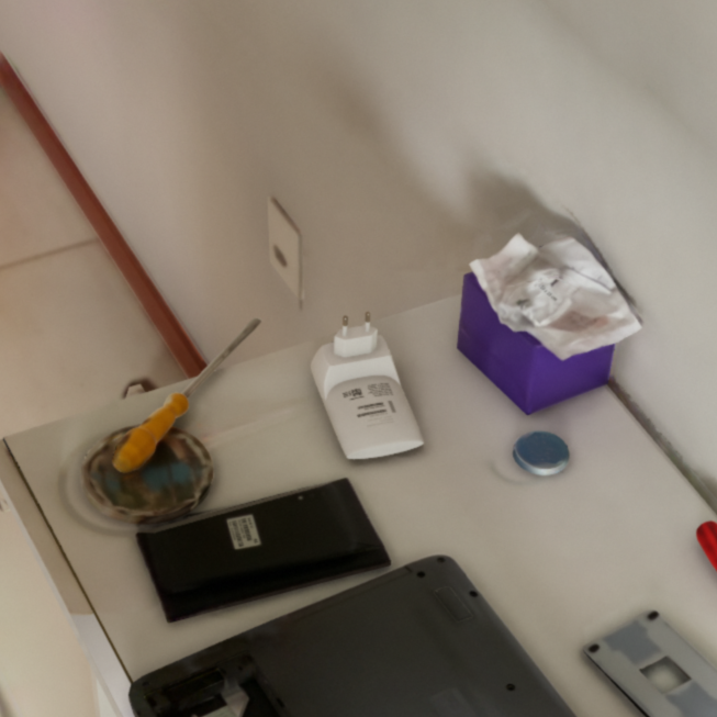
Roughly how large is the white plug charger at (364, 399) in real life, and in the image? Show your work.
Actual size ≈ 10.5 cm
Opposite edges: (339, 331), (386, 455)
Size in pixels = √((386 − 339)² + (455 − 331)²) = 133 px
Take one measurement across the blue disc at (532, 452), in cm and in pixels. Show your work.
Actual size ≈ 4.4 cm
Opposite edges: (512, 452), (569, 452)
Size in pixels = 569 − 512 = 57 px
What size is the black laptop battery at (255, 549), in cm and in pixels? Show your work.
Actual size ≈ 17.1 cm
Opposite edges: (150, 577), (371, 520)
Size in pixels = √((371 − 150)² + (577 − 520)²) = 228 px
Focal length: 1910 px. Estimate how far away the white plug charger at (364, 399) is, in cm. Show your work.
Distance from the camera = focal length × actual size ÷ size in pixels = 1910 × 10.5 ÷ 133 = 150.8 cm
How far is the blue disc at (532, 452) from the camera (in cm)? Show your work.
Distance from the camera = focal length × actual size ÷ size in pixels = 1910 × 4.4 ÷ 57 = 147.4 cm
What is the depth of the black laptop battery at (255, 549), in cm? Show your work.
Distance from the camera = focal length × actual size ÷ size in pixels = 1910 × 17.1 ÷ 228 = 143.3 cm
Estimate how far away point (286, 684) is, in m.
1.31
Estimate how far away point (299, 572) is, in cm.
139.5
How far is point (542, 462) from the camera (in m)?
1.47
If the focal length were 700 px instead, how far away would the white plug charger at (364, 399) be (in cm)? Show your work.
Distance from the camera = focal length × actual size ÷ size in pixels = 700 × 10.5 ÷ 133 = 55.3 cm
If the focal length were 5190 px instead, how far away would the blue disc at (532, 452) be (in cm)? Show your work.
Distance from the camera = focal length × actual size ÷ size in pixels = 5190 × 4.4 ÷ 57 = 400.6 cm
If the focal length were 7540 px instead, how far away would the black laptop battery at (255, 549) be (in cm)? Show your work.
Distance from the camera = focal length × actual size ÷ size in pixels = 7540 × 17.1 ÷ 228 = 565.5 cm
